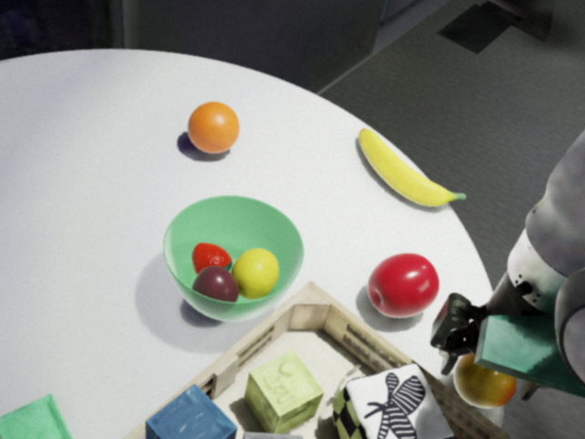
<question>Say the depth of the yellow banana at (414, 190). Answer in cm.</question>
<answer>Around 89.6 cm.</answer>
<question>What's the z-distance of the light green block at (299, 393) from the camera (cm)?</question>
<answer>The camera is 63.3 cm from the light green block at (299, 393).</answer>
<question>Estimate how far from the lens point (528, 248) is. Answer in cm.</question>
<answer>Somewhere near 54.1 cm.</answer>
